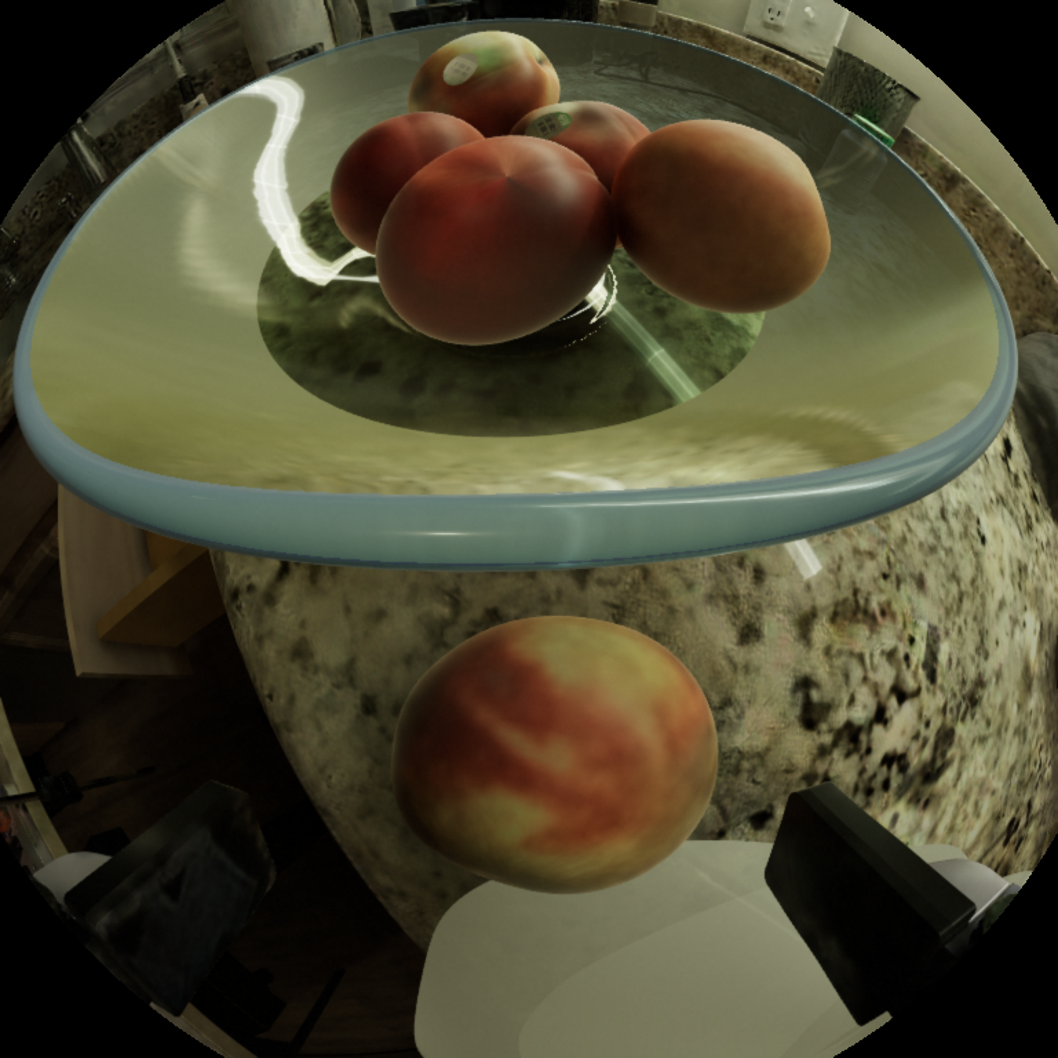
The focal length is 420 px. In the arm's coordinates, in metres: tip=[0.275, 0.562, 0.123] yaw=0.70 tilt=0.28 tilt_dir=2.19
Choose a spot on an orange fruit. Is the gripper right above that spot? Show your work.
Orange fruit: pixel (769, 233)
Going straight down, the gripper lands at: (519, 753)
Offset right in the picture ≈ 0.057 m
Offset up in the picture ≈ 0.117 m
Picture right, in the arm's axes = (cos(yaw), sin(yaw)) = (cos(0.70), sin(0.70)) = (0.765, 0.644)
Picture up, in the arm's axes = (-sin(yaw), cos(yaw)) = (-0.644, 0.765)
Move = offset right × picture right + offset up × picture up = 0.057 × (0.765, 0.644) + 0.117 × (-0.644, 0.765) = (-0.032, 0.126) m
New position = tip + move = (0.275, 0.562) + (-0.032, 0.126) = (0.243, 0.688) m
Distance to move = √((-0.032)² + 0.126²) = 0.130 m
Lined up (within 0.02 m)? 0.130 ≥ 0.02, so no
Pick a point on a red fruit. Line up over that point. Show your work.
Red fruit: pixel (448, 266)
Going straight down, the gripper lands at: (519, 753)
Offset right in the picture ≈ -0.018 m
Offset up in the picture ≈ 0.116 m
Picture right, in the arm's axes = (cos(yaw), sin(yaw)) = (cos(0.70), sin(0.70)) = (0.765, 0.644)
Picture up, in the arm's axes = (-sin(yaw), cos(yaw)) = (-0.644, 0.765)
Move = offset right × picture right + offset up × picture up = -0.018 × (0.765, 0.644) + 0.116 × (-0.644, 0.765) = (-0.088, 0.077) m
New position = tip + move = (0.275, 0.562) + (-0.088, 0.077) = (0.187, 0.639) m
Distance to move = √((-0.088)² + 0.077²) = 0.117 m
Already lined up (within 0.02 m)? 0.117 ≥ 0.02, so no
